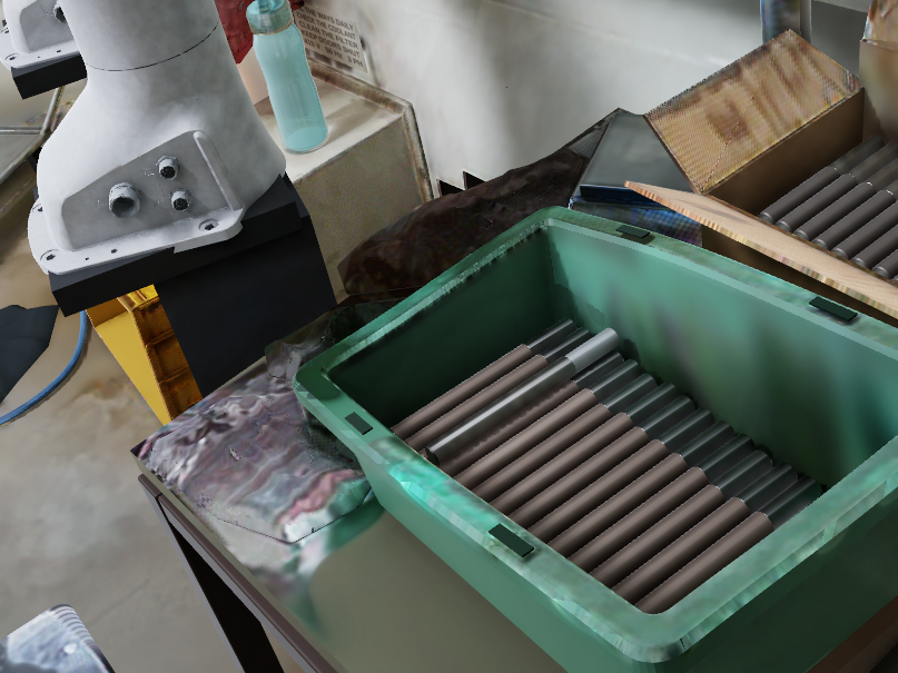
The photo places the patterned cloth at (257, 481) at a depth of 71.0 centimeters.
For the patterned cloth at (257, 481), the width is 8.3 centimeters.
